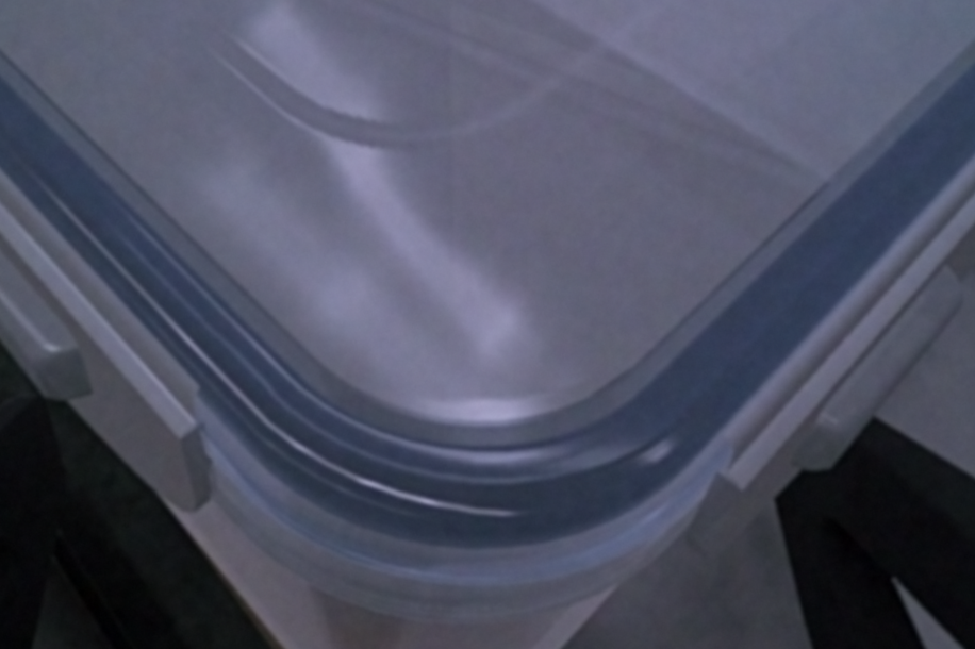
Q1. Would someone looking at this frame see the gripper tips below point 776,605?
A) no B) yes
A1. A) no

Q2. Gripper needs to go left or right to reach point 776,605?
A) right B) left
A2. A) right

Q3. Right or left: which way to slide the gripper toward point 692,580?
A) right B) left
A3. A) right

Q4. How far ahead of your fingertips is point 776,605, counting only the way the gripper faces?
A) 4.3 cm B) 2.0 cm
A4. B) 2.0 cm

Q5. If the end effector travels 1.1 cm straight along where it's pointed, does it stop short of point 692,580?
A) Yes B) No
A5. A) Yes

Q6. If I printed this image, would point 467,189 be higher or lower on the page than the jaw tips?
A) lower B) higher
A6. B) higher

